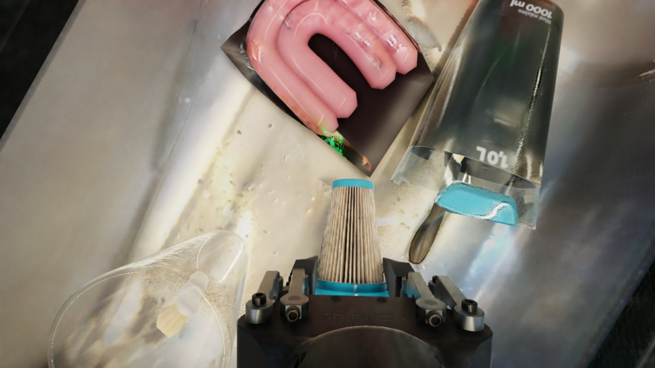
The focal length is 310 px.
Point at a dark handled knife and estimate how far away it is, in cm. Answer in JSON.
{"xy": [430, 230], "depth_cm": 28.8}
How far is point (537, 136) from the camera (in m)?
0.232
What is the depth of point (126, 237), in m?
0.268
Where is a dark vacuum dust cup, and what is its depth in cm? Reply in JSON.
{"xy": [491, 61], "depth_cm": 23.9}
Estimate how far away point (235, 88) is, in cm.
27.3
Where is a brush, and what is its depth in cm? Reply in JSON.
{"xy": [188, 305], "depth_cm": 12.9}
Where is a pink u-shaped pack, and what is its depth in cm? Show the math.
Location: (369, 59)
Opposite edges: (260, 2), (409, 116)
Size in the image = √((409 - 260)² + (116 - 2)²) = 188 px
Physical size ≈ 15.7 cm
Depth = focal length · physical size / size in the image = 310 · 15.7 / 188 = 25.9 cm
